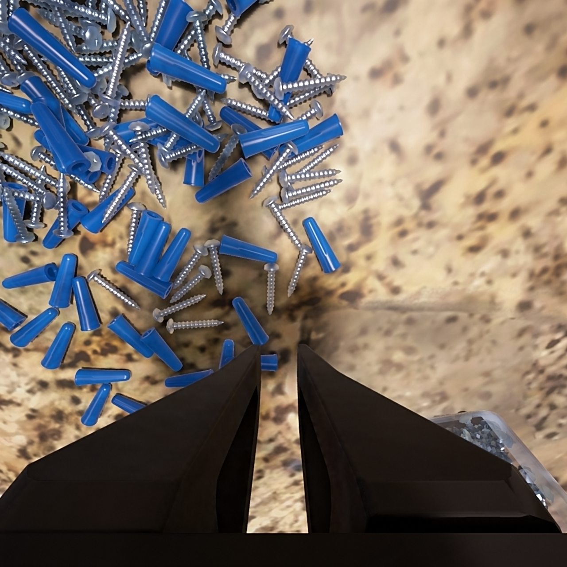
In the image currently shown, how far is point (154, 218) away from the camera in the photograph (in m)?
0.148

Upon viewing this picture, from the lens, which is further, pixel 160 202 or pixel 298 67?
pixel 160 202

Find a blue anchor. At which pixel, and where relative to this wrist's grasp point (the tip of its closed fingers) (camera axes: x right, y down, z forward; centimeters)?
(145, 236), offset (-6.3, -4.9, 4.1)

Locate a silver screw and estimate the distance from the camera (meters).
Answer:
(267, 267), 0.158 meters

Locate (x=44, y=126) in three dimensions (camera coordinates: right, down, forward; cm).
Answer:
(-8.9, -5.8, 11.9)

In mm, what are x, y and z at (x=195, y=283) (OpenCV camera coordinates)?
(-45, 0, 163)

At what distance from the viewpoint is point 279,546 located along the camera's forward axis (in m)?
0.028

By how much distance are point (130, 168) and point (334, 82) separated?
0.303 feet

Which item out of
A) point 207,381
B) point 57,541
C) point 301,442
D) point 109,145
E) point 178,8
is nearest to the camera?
point 57,541

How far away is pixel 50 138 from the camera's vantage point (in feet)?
0.392

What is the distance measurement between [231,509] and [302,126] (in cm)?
12.8

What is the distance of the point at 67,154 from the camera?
0.119 m

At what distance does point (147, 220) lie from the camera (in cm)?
14.7

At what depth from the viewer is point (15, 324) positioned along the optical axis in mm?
172

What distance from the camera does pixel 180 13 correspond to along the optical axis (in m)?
0.120

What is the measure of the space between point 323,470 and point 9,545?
0.226 feet

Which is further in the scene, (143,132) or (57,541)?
(143,132)

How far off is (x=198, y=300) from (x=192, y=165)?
6.7 cm

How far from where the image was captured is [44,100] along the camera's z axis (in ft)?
0.407
